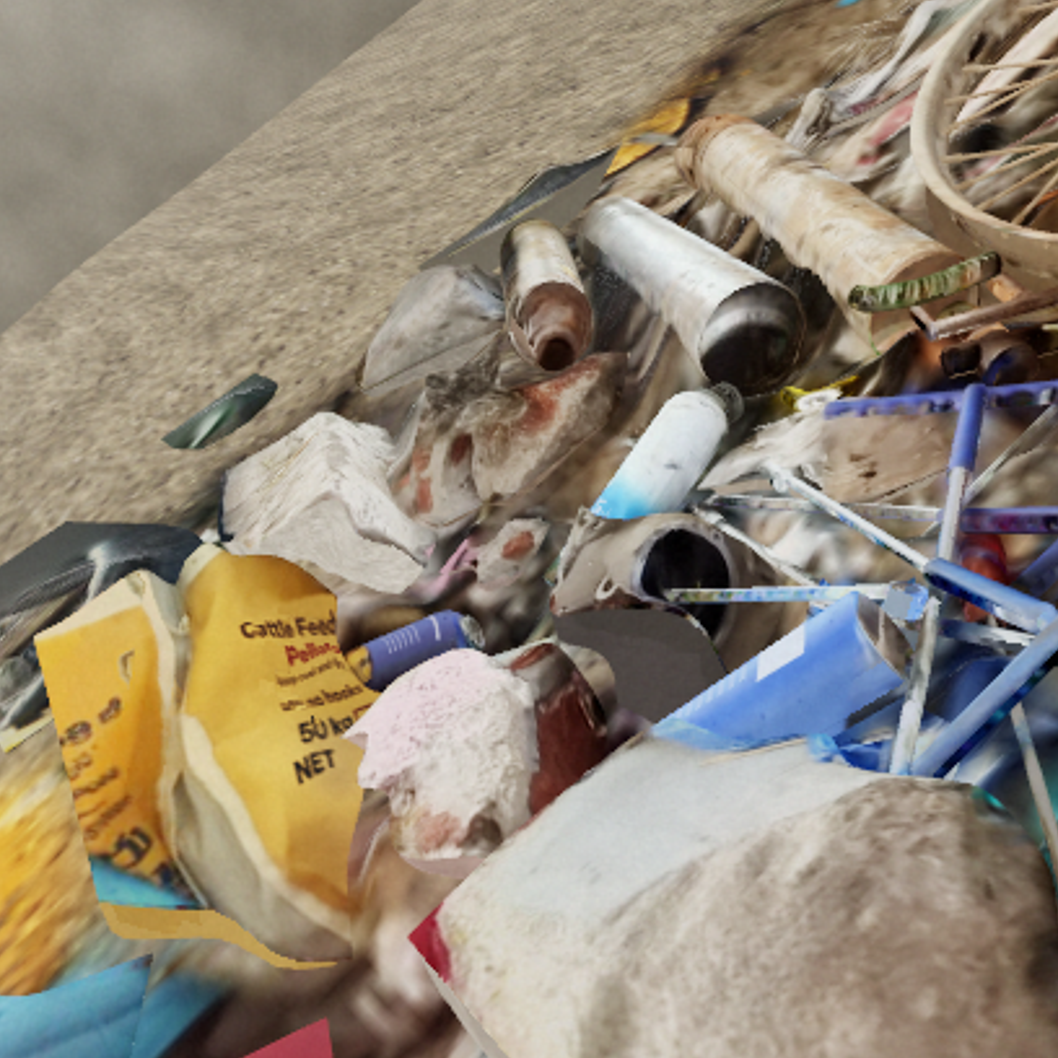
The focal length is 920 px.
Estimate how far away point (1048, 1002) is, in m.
0.305
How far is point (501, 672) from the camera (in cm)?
62.6
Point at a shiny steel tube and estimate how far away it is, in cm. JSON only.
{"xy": [706, 294], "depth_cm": 75.6}
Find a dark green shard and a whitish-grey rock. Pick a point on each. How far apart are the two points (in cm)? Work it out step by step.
Dark green shard: at (193, 439), depth ≈ 112.7 cm
Whitish-grey rock: at (299, 478), depth ≈ 84.6 cm
Difference across the image ≈ 21.8 cm
Depth difference = 112.7 − 84.6 = 28.1 cm
Distance = √(difference across the image² + depth difference²) = √(21.8² + 28.1²) = 35.6 cm
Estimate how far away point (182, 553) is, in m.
0.976
